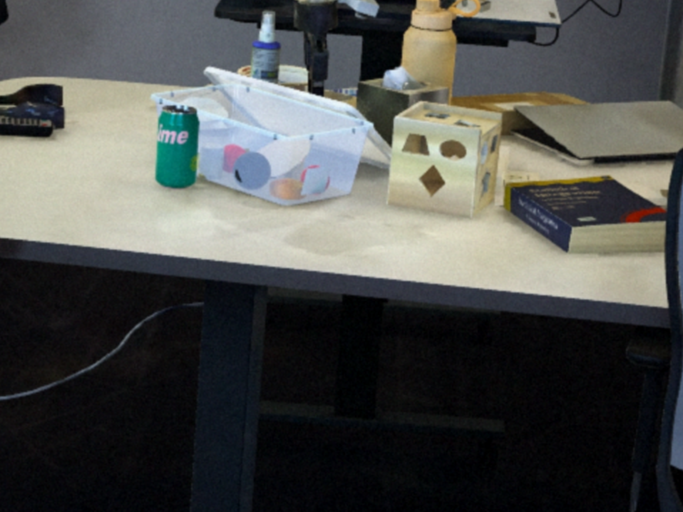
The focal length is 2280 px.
(1) Of the two, the blue book at (620, 220) and the spray bottle at (263, 52), which one is farther back?
[A] the spray bottle
[B] the blue book
Solution: A
(2) The silver laptop at (663, 123) to the wooden shape sorter cube at (425, 164), how far?
[A] 151 cm
[B] 74 cm
Solution: B
(3) Which is the closer of the two, pixel (181, 498) or the wooden shape sorter cube at (425, 164)?
[A] the wooden shape sorter cube at (425, 164)
[B] pixel (181, 498)
Solution: A
(4) Next, the distance between the spray bottle at (263, 52) and the translucent plastic container at (233, 77).
[A] 44 cm
[B] 75 cm
[C] 26 cm
[D] 15 cm
Solution: C
(5) I'd like to know which is nearer the camera: pixel (280, 504) or the translucent plastic container at (233, 77).
[A] pixel (280, 504)
[B] the translucent plastic container at (233, 77)
Solution: B
(6) Less than 700 cm from the camera: is that where pixel (535, 422) is?
[A] Yes
[B] No
Solution: A
